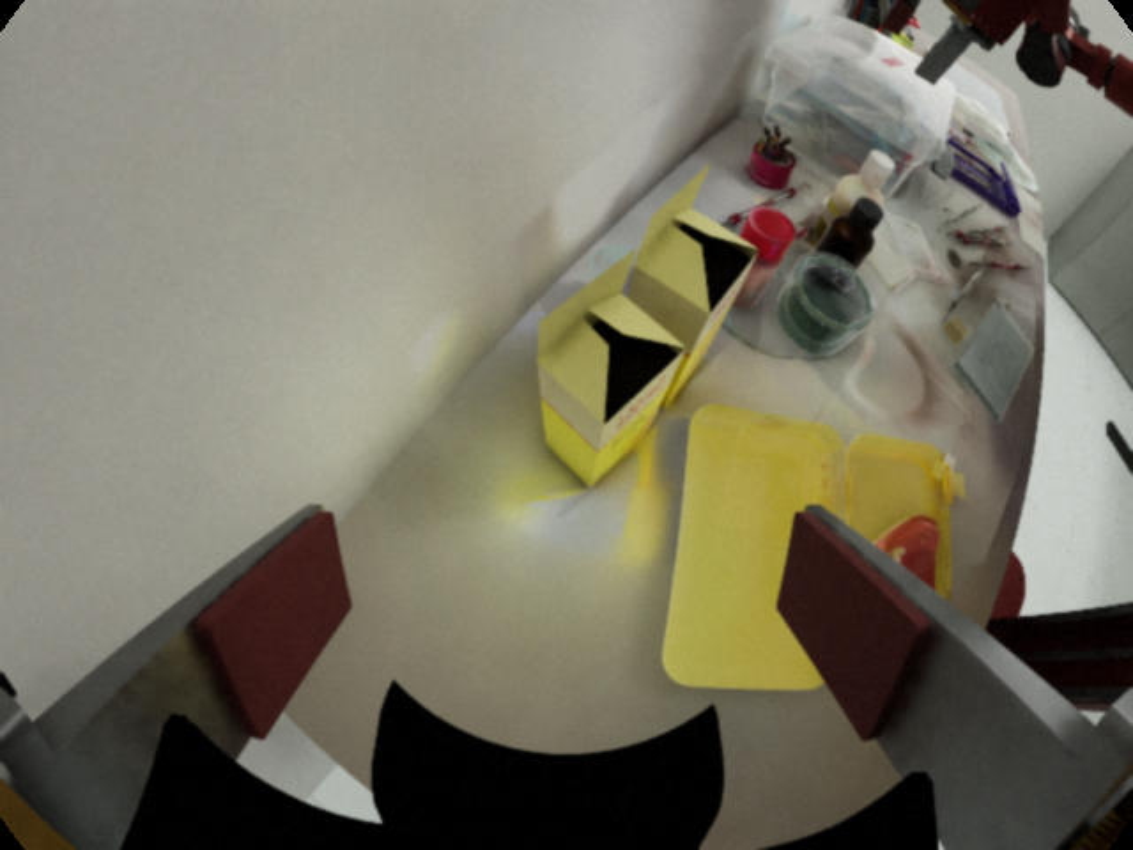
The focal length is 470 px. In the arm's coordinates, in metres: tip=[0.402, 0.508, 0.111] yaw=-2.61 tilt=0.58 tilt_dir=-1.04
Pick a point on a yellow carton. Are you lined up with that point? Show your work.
Yellow carton: at (625, 386)
Where the gripper would land: (564, 587)
Offset right in the picture ~ 0.027 m
Offset up in the picture ~ 0.083 m
Picture right, in the arm's axes = (cos(yaw), sin(yaw)) = (cos(-2.61), sin(-2.61)) = (-0.862, -0.507)
Picture up, in the arm's axes = (-sin(yaw), cos(yaw)) = (0.507, -0.862)
Move = offset right * picture right + offset up * picture up = 0.027 * (-0.862, -0.507) + 0.083 * (0.507, -0.862) = (0.019, -0.085) m
New position = tip + move = (0.402, 0.508) + (0.019, -0.085) = (0.421, 0.423) m
Distance to move = sqrt(0.019**2 + (-0.085)**2) = 0.087 m
Lined up (within 0.02 m)? 0.087 >= 0.02, so no
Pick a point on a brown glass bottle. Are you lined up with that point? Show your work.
Brown glass bottle: at (855, 245)
Where the gripper would land: (564, 587)
Offset right in the picture ~ 0.224 m
Offset up in the picture ~ 0.231 m
Picture right, in the arm's axes = (cos(yaw), sin(yaw)) = (cos(-2.61), sin(-2.61)) = (-0.862, -0.507)
Picture up, in the arm's axes = (-sin(yaw), cos(yaw)) = (0.507, -0.862)
Move = offset right * picture right + offset up * picture up = 0.224 * (-0.862, -0.507) + 0.231 * (0.507, -0.862) = (-0.076, -0.313) m
New position = tip + move = (0.402, 0.508) + (-0.076, -0.313) = (0.326, 0.195) m
Distance to move = sqrt((-0.076)**2 + (-0.313)**2) = 0.322 m
Lined up (within 0.02 m)? 0.322 >= 0.02, so no
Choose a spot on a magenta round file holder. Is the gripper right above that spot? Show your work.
Magenta round file holder: at (756, 165)
Where the gripper would land: (564, 587)
Offset right in the picture ~ 0.184 m
Offset up in the picture ~ 0.364 m
Picture right, in the arm's axes = (cos(yaw), sin(yaw)) = (cos(-2.61), sin(-2.61)) = (-0.862, -0.507)
Picture up, in the arm's axes = (-sin(yaw), cos(yaw)) = (0.507, -0.862)
Move = offset right * picture right + offset up * picture up = 0.184 * (-0.862, -0.507) + 0.364 * (0.507, -0.862) = (0.026, -0.407) m
New position = tip + move = (0.402, 0.508) + (0.026, -0.407) = (0.428, 0.101) m
Distance to move = sqrt(0.026**2 + (-0.407)**2) = 0.408 m
Lined up (within 0.02 m)? 0.408 >= 0.02, so no
